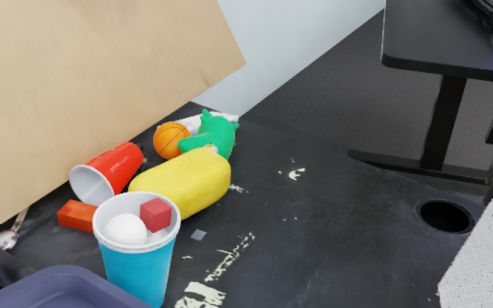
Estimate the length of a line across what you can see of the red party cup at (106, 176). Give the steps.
Real size ≈ 11.1 cm
Edge pixels: (74, 192), (143, 158)
Size in the image = √((143 - 74)² + (192 - 158)²) = 77 px
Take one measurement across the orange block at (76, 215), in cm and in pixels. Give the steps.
Real size ≈ 3.8 cm
Edge pixels: (73, 227), (80, 202)
Size in the image = √((80 - 73)² + (227 - 202)²) = 26 px
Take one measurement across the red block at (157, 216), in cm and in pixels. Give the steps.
Real size ≈ 3.4 cm
Edge pixels: (150, 200), (162, 228)
Size in the image = √((162 - 150)² + (228 - 200)²) = 30 px
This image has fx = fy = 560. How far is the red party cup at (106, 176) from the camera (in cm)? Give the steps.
Distance from the camera = focal length · real size / size in the image = 560 · 11.1 / 77 = 80.7 cm
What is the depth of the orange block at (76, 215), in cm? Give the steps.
Distance from the camera = focal length · real size / size in the image = 560 · 3.8 / 26 = 81.8 cm
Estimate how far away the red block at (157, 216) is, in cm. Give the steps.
Distance from the camera = focal length · real size / size in the image = 560 · 3.4 / 30 = 63.5 cm
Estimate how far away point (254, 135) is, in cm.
101.0
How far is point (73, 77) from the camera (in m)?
0.838
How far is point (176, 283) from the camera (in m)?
0.696
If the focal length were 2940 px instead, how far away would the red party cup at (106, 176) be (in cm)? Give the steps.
Distance from the camera = focal length · real size / size in the image = 2940 · 11.1 / 77 = 423.8 cm
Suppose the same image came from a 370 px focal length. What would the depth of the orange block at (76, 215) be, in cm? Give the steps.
Distance from the camera = focal length · real size / size in the image = 370 · 3.8 / 26 = 54.1 cm
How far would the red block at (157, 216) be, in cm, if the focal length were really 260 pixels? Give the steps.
Distance from the camera = focal length · real size / size in the image = 260 · 3.4 / 30 = 29.5 cm
